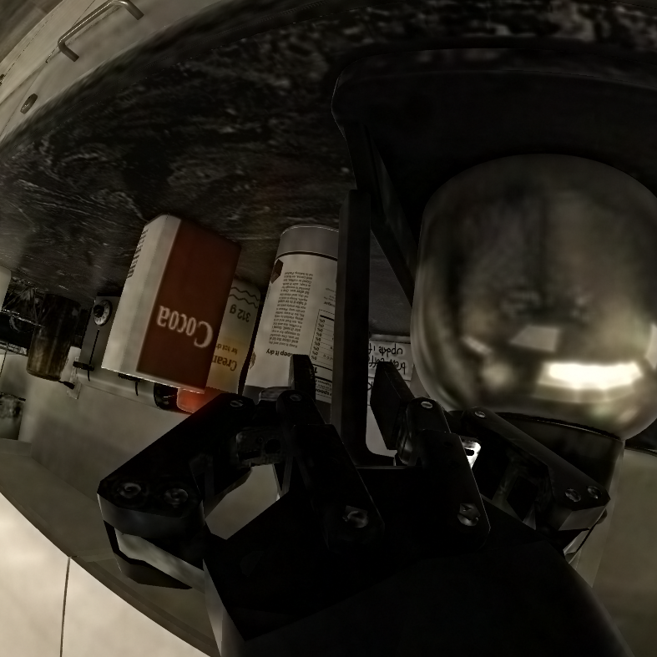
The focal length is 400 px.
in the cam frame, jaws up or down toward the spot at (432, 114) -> up
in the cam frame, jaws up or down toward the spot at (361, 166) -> up
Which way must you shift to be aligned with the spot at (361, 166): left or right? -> right
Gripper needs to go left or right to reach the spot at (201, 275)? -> left
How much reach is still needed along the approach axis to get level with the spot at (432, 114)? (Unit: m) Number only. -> 0.017
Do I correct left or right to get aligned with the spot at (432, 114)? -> right
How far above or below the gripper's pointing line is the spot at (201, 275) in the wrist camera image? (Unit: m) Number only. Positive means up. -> 0.005
